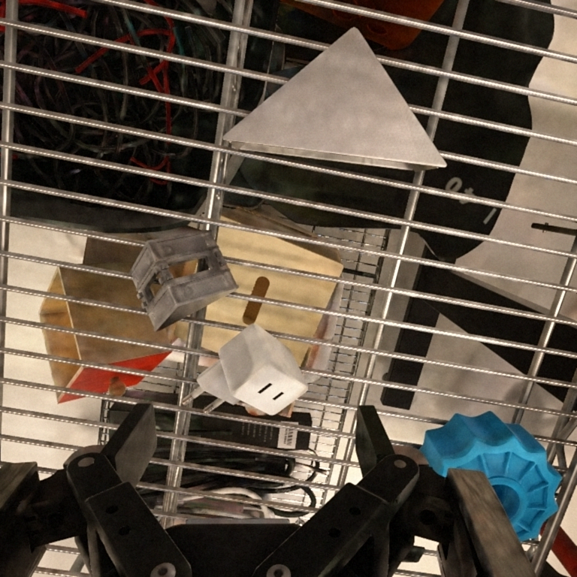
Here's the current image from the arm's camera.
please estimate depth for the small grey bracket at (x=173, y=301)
20.7 cm

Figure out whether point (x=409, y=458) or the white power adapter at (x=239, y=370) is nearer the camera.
point (x=409, y=458)

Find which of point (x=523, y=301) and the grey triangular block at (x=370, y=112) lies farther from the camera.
point (x=523, y=301)

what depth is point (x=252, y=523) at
11.4 cm

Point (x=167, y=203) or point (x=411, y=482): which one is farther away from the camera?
point (x=167, y=203)

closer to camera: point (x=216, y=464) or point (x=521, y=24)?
point (x=521, y=24)

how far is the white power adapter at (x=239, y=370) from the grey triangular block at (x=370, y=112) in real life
14.0 cm

